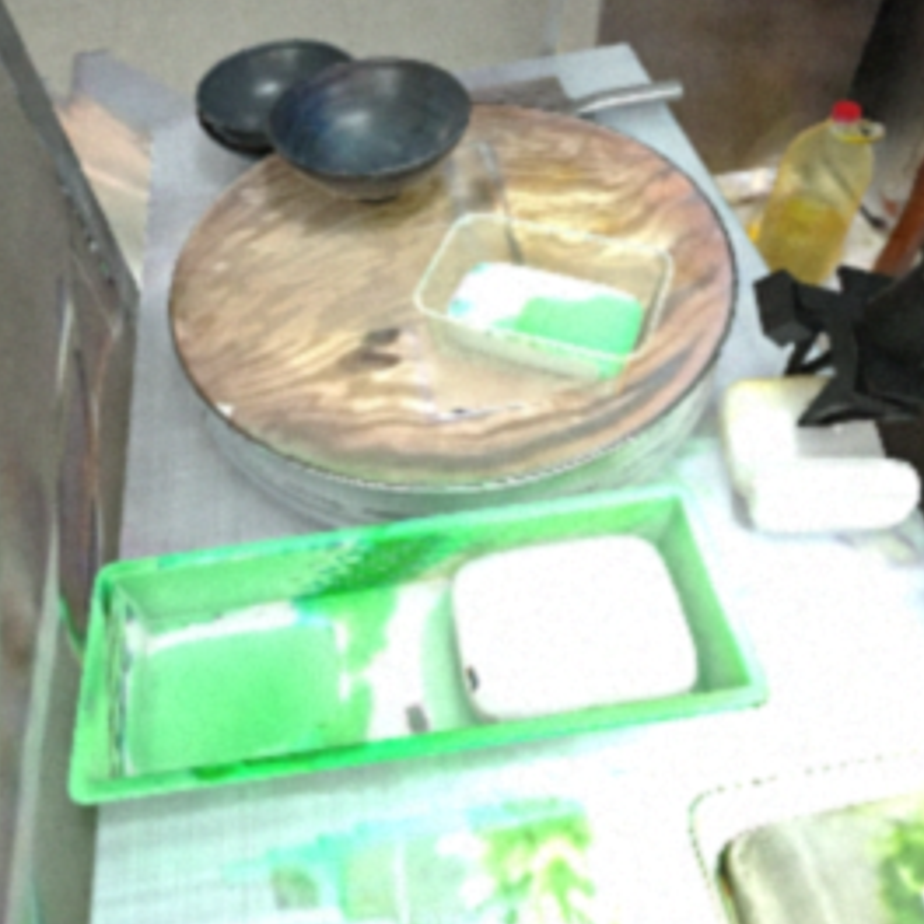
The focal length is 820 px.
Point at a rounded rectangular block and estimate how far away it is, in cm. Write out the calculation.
Location: (775, 484)
Edges: (725, 453), (885, 453)
Size in the image = 885 - 725 = 160 px
Physical size ≈ 11.4 cm
Distance from the camera = focal length * physical size / size in the image = 820 * 11.4 / 160 = 58.4 cm
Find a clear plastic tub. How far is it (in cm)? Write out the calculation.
Location: (470, 337)
Edges: (427, 271), (654, 329)
Size in the image = sqrt((654 - 427)^2 + (329 - 271)^2) = 234 px
Physical size ≈ 16.9 cm
Distance from the camera = focal length * physical size / size in the image = 820 * 16.9 / 234 = 59.2 cm
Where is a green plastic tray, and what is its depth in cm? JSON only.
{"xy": [278, 656], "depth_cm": 57.8}
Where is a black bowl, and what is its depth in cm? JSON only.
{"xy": [348, 148], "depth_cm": 78.2}
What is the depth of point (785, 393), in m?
0.64
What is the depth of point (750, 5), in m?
1.58
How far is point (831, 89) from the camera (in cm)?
174.6
